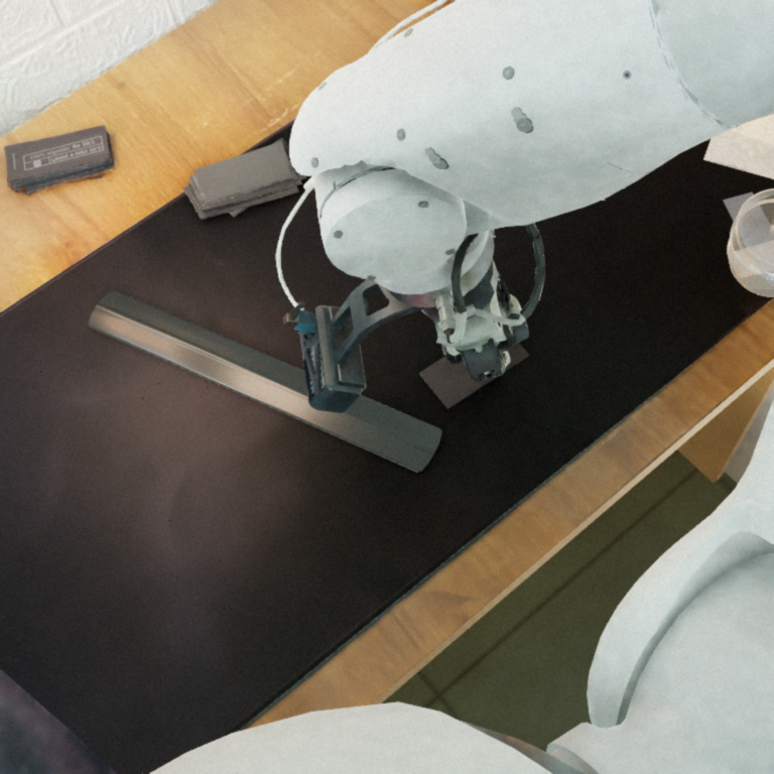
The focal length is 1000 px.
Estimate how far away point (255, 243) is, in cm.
84.5
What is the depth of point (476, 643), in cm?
145.4
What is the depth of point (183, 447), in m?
0.765
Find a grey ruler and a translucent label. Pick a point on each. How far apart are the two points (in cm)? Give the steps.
Grey ruler: pixel (366, 417), depth ~ 76.0 cm
Translucent label: pixel (761, 241), depth ~ 74.1 cm
Gap in the image plane ~ 32.1 cm
Depth gap = 76.0 - 74.1 = 1.9 cm
Straight-line distance = sqrt(gap in the image plane**2 + depth gap**2) = sqrt(32.1**2 + 1.9**2) = 32.2 cm
